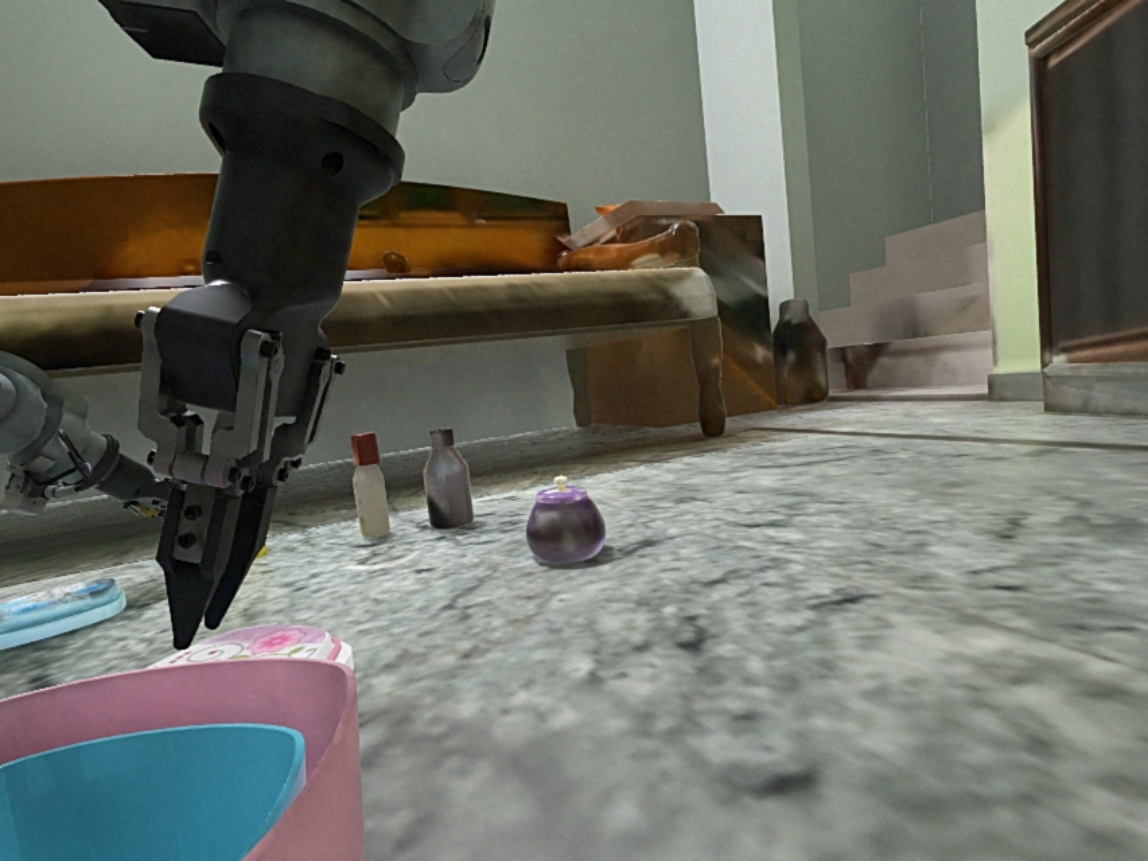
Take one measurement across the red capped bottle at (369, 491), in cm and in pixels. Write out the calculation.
True span ≈ 10.4 cm
Opposite edges: (366, 465), (375, 536)
Span in the image = √((375 - 366)² + (536 - 465)²) = 72 px
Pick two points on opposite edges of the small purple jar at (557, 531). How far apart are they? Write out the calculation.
True span ≈ 8.9 cm
Opposite edges: (526, 535), (605, 526)
Span in the image = √((605 - 526)² + (535 - 526)²) = 80 px
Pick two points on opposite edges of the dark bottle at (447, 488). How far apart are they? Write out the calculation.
True span ≈ 11.9 cm
Opposite edges: (443, 446), (452, 528)
Span in the image = √((452 - 443)² + (528 - 446)²) = 82 px
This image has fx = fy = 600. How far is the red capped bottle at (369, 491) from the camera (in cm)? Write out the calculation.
Depth = focal length × true span / span in the image = 600 × 10.4 / 72 = 86.7 cm
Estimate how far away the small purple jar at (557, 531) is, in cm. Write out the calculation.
Depth = focal length × true span / span in the image = 600 × 8.9 / 80 = 66.8 cm
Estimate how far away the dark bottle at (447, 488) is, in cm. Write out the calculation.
Depth = focal length × true span / span in the image = 600 × 11.9 / 82 = 87.1 cm
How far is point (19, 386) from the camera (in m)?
0.609
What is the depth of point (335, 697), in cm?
23.8
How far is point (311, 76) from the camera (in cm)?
19.9
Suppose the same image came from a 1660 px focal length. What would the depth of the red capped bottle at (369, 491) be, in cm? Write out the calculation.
Depth = focal length × true span / span in the image = 1660 × 10.4 / 72 = 239.8 cm
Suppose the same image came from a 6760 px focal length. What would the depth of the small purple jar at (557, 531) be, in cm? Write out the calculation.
Depth = focal length × true span / span in the image = 6760 × 8.9 / 80 = 752.0 cm
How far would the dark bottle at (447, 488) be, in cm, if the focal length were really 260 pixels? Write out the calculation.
Depth = focal length × true span / span in the image = 260 × 11.9 / 82 = 37.7 cm
